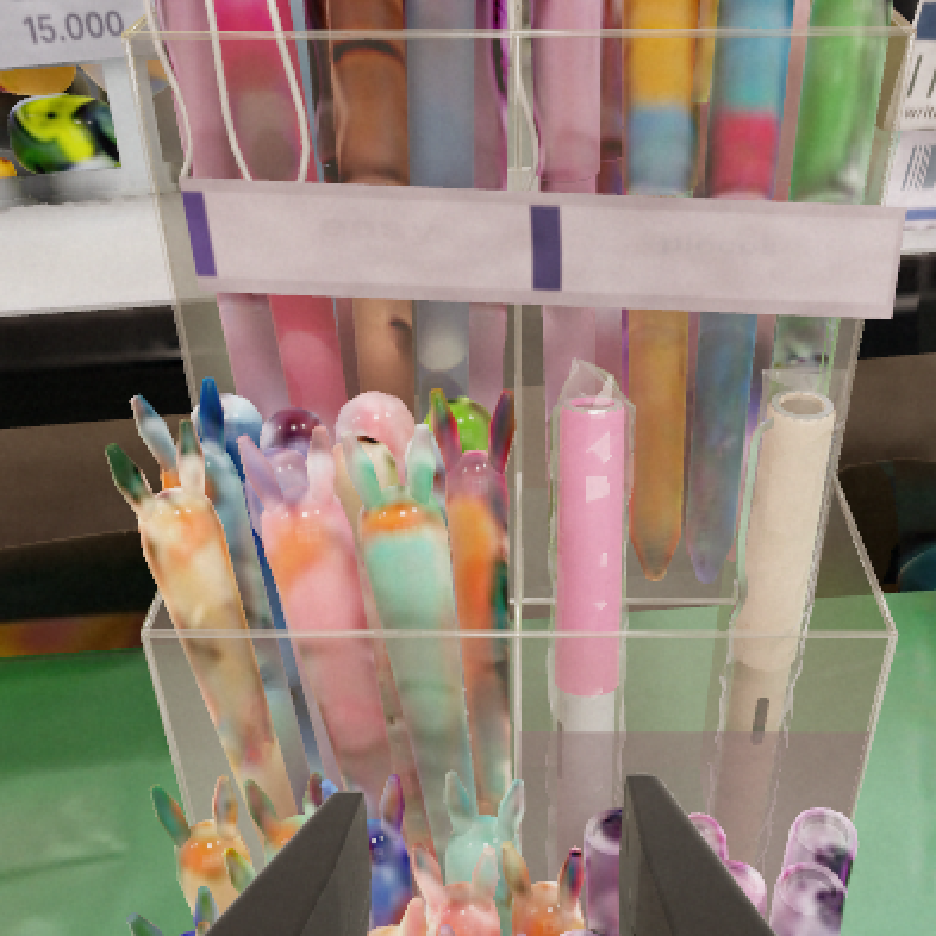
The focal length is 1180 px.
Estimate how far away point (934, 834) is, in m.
0.393
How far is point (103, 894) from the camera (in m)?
0.377
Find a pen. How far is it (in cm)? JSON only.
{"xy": [198, 553], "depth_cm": 19.1}
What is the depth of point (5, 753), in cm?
42.7
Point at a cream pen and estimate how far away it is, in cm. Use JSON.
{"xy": [789, 458], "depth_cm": 21.1}
